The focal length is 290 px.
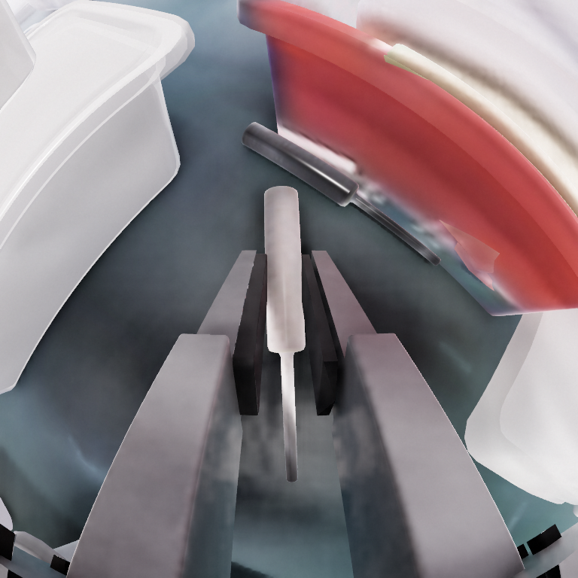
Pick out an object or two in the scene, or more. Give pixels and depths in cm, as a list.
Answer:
- metallic cylinder (281, 256): 7.7 cm
- grey cylinder (317, 169): 9.4 cm

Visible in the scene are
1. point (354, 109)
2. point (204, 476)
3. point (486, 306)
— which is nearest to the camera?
point (204, 476)

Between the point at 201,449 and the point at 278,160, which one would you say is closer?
the point at 201,449

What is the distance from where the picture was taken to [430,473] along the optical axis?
18mm

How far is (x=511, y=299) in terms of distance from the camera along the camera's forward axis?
79 millimetres

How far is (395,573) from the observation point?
0.52 inches

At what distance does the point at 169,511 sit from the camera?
0.048 feet

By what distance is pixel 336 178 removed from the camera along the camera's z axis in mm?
93

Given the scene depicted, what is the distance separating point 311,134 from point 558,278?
90mm

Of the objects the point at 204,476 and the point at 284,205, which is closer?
the point at 204,476

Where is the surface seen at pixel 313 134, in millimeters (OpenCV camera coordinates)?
(8, -53, 87)

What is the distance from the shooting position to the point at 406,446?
0.020 m

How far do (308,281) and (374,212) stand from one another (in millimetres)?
50

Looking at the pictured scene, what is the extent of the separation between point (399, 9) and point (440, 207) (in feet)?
0.195

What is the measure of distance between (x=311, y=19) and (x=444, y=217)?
6.5 centimetres

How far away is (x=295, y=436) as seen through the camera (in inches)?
2.89

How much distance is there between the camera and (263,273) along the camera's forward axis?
6.5cm

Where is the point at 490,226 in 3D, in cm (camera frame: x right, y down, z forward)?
(5.5, -1.7, 6.3)
